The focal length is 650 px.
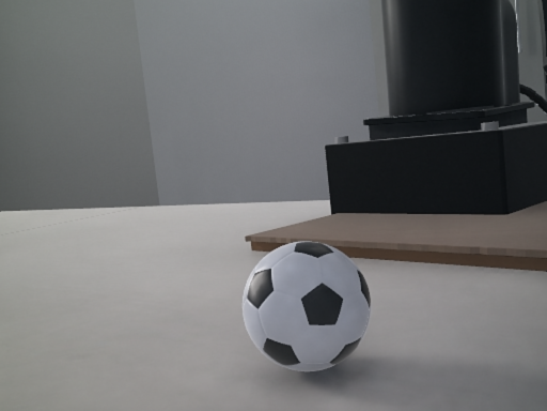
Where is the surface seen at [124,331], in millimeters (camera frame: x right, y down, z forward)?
(-54, 46, 237)

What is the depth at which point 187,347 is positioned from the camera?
0.21 metres

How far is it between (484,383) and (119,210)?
2.058ft

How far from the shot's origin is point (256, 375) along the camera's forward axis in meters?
0.18

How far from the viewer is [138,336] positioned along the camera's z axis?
22.8 centimetres

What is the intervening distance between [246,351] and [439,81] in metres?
0.24

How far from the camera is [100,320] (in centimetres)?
25.6

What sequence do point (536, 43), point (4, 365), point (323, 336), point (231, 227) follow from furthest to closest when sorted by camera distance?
point (536, 43) → point (231, 227) → point (4, 365) → point (323, 336)

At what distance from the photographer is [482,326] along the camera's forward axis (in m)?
0.20

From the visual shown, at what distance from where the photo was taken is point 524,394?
0.15 meters

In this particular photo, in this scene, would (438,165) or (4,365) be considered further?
(438,165)

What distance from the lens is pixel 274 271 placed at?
0.545ft

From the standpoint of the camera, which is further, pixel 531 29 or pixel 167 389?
pixel 531 29

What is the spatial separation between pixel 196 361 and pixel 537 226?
186 mm

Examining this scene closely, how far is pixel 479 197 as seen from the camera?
35.7 centimetres

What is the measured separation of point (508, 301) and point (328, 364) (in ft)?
0.28

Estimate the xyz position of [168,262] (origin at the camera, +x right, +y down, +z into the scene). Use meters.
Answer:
(-0.059, 0.032, 0.368)

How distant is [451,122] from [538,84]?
1338 millimetres

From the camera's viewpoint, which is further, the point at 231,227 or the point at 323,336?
the point at 231,227

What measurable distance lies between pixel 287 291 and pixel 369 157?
25.6cm

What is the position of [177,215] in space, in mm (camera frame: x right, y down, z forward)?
(-90, 10, 615)

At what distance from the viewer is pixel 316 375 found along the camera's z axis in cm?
17.4

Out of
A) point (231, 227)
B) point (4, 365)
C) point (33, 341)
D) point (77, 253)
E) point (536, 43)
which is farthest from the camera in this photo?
point (536, 43)
